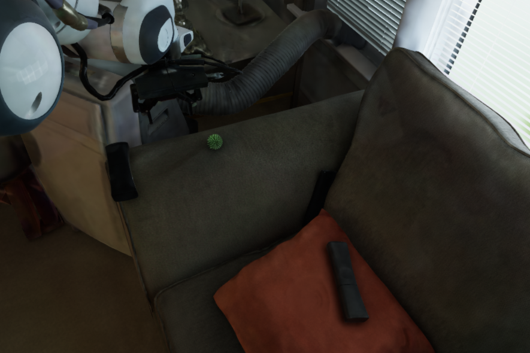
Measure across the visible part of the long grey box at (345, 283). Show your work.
Physical size ≈ 19.1 cm
Edges: (333, 241), (357, 322)
Size in pixels = √((357 − 333)² + (322 − 241)²) = 84 px
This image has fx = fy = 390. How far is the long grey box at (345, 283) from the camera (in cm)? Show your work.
Distance = focal length × physical size / size in pixels = 390 × 19.1 / 84 = 88.7 cm
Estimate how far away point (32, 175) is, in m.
1.355
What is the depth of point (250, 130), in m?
1.067
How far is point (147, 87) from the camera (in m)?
0.717
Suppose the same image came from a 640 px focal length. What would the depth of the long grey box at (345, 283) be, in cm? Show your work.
Distance = focal length × physical size / size in pixels = 640 × 19.1 / 84 = 145.5 cm
